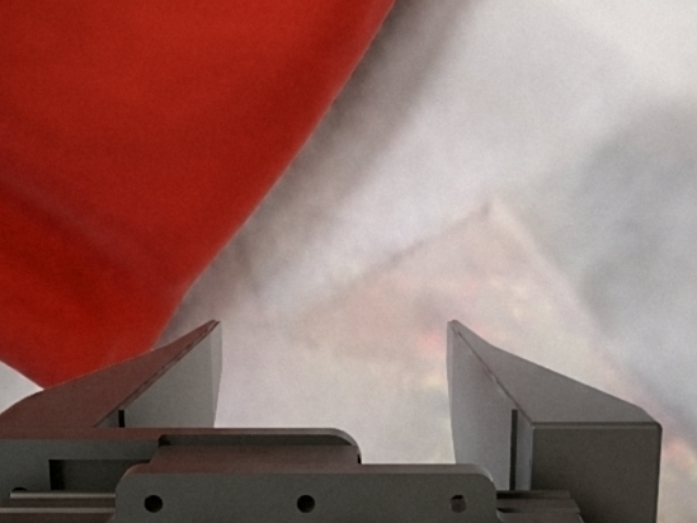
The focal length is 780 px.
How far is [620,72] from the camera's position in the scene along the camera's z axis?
0.28 metres

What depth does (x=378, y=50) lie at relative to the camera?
327 millimetres

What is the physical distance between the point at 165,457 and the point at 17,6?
0.16 m

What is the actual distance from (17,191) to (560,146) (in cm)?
19.5

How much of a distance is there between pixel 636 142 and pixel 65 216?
208 millimetres

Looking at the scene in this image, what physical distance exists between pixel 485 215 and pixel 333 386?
0.343ft

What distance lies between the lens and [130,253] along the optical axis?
0.31 meters

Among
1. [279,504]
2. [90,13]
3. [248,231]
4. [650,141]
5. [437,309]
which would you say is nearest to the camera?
[279,504]

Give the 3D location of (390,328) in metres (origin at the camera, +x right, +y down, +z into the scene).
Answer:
(0.018, 0.028, 0.331)

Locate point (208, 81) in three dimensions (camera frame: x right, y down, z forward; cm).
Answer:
(-4.6, -5.9, 26.1)

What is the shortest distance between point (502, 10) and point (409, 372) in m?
0.15

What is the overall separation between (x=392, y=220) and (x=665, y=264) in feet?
0.36

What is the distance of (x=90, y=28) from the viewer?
0.783 ft

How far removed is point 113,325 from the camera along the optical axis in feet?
1.13

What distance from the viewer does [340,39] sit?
0.27 meters

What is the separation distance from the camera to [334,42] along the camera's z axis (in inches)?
10.74

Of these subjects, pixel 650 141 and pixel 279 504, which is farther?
pixel 650 141

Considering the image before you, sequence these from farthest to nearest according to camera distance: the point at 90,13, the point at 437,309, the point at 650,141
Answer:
1. the point at 437,309
2. the point at 650,141
3. the point at 90,13

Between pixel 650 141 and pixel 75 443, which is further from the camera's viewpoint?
pixel 650 141

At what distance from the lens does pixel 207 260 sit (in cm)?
33.4

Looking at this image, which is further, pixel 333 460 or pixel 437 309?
pixel 437 309

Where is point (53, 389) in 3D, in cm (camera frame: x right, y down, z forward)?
(-5.2, 2.2, 13.8)

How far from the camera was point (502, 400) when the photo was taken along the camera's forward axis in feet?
0.44
